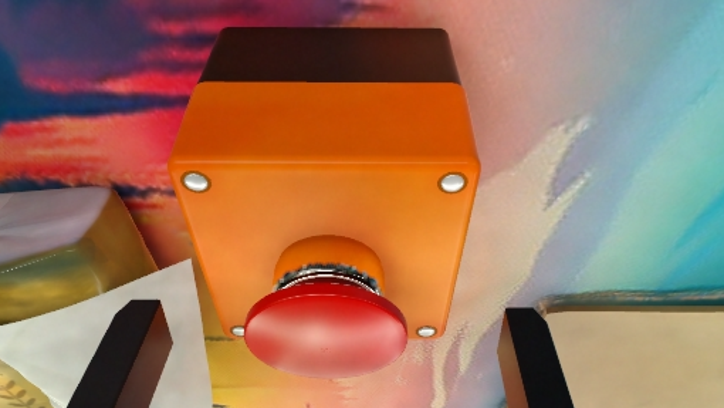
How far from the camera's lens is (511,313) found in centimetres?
12.6

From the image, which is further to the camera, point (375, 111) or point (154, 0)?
point (154, 0)

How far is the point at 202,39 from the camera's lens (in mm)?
164

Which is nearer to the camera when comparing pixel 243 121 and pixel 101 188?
pixel 243 121

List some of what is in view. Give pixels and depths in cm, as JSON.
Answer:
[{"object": "orange button box", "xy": [347, 242], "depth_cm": 13.3}]

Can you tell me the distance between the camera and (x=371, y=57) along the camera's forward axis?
14.6 centimetres

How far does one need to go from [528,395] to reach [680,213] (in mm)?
153

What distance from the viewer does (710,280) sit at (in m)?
0.253

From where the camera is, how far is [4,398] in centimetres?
22.1

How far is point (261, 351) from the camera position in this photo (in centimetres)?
13.1

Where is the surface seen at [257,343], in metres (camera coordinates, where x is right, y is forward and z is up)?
(-0.025, 0.128, -0.033)

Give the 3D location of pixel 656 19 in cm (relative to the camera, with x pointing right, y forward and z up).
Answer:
(8.8, 15.9, 5.5)

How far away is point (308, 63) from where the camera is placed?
0.144 metres

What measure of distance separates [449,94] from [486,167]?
0.242 feet

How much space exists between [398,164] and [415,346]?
7.95 inches

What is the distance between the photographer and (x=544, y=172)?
204 mm

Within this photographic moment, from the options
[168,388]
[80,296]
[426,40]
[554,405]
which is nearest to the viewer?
[554,405]

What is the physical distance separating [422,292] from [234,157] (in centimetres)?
6.7
